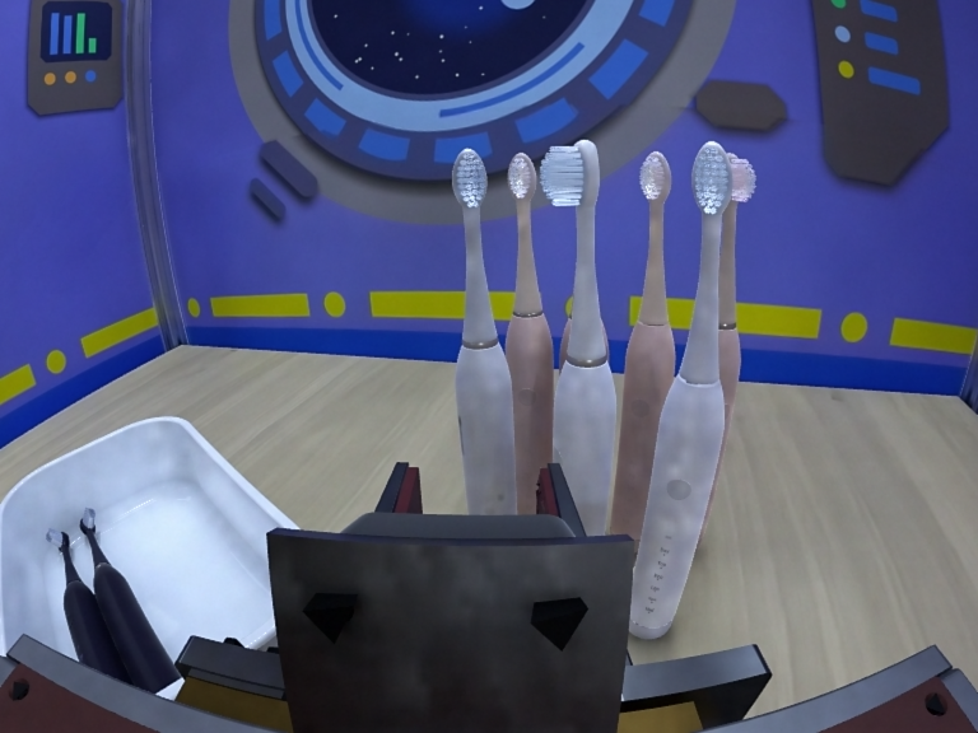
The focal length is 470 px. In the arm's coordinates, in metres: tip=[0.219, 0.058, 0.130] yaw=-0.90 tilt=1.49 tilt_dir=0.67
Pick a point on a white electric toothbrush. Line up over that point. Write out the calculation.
White electric toothbrush: at (488, 472)
Going straight down, the gripper lands at: (497, 687)
Gap right in the picture ~ 0.001 m
Gap up in the picture ~ 0.061 m
Picture right, in the arm's axes = (cos(yaw), sin(yaw)) = (cos(-0.90), sin(-0.90)) = (0.622, -0.783)
Picture up, in the arm's axes = (-sin(yaw), cos(yaw)) = (0.783, 0.622)
Move = gap right * picture right + gap up * picture up = 0.001 * (0.622, -0.783) + 0.061 * (0.783, 0.622) = (0.048, 0.037) m
New position = tip + move = (0.219, 0.058) + (0.048, 0.037) = (0.267, 0.095) m
Distance to move = sqrt(0.048**2 + 0.037**2) = 0.061 m
Already lined up (within 0.02 m)? 0.061 >= 0.02, so no
